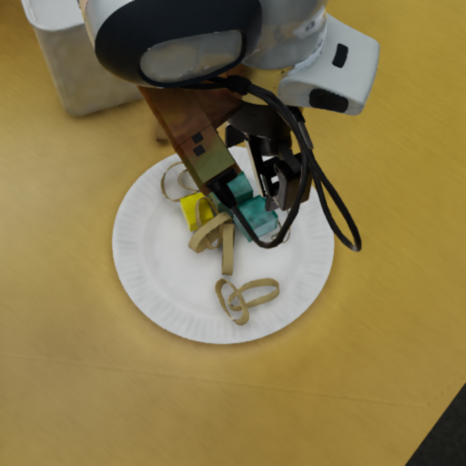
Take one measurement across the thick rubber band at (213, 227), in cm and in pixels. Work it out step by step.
Real size ≈ 5.3 cm
Opposite edges: (192, 249), (228, 213)
Size in pixels = √((228 - 192)² + (249 - 213)²) = 51 px
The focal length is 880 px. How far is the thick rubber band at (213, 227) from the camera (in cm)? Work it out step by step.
Distance from the camera = focal length × real size / size in pixels = 880 × 5.3 / 51 = 91.5 cm
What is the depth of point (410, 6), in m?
1.065
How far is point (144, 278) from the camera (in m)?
0.881
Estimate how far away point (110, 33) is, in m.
0.563
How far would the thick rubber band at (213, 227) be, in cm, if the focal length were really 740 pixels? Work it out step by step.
Distance from the camera = focal length × real size / size in pixels = 740 × 5.3 / 51 = 76.9 cm
